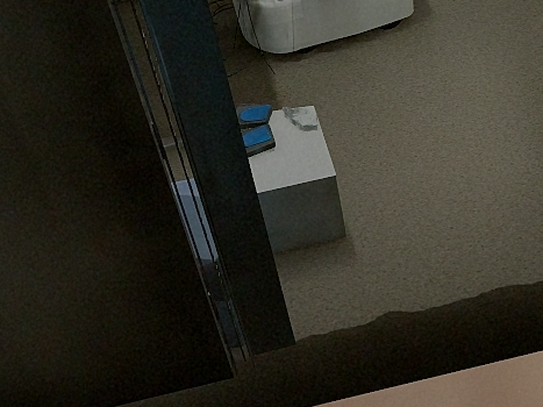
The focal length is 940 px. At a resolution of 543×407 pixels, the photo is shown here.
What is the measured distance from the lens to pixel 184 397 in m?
2.915

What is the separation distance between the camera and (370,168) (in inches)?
141.31

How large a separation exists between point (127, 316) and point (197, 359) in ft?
0.948

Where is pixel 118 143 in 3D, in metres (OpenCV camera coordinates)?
(-0.380, -0.148, 2.337)

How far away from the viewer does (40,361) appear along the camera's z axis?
2775 millimetres

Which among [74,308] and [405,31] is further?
[405,31]

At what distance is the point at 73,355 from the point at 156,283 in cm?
36.8

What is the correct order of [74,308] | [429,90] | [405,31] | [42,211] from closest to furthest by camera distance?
1. [42,211]
2. [74,308]
3. [429,90]
4. [405,31]

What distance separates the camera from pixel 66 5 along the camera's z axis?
6.854ft

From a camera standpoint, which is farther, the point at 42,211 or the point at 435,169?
the point at 435,169

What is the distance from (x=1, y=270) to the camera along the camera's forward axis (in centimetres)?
253.7

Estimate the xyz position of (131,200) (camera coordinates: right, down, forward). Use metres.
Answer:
(-0.364, -0.008, 2.454)

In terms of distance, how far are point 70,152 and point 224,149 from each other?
0.401 metres

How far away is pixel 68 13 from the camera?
2102 mm

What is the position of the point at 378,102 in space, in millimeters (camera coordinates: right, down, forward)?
(444, -417, 3900)

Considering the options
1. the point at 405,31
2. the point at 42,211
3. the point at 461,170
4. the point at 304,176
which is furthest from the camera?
the point at 405,31

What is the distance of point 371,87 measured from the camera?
3.992 metres

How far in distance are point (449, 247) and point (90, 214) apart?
4.293 ft

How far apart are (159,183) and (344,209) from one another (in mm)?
1150

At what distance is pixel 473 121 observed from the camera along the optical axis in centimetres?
368.7

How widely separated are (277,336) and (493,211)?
917mm

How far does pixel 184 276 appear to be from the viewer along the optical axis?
2648 mm

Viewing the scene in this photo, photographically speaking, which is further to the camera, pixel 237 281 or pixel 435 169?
pixel 435 169
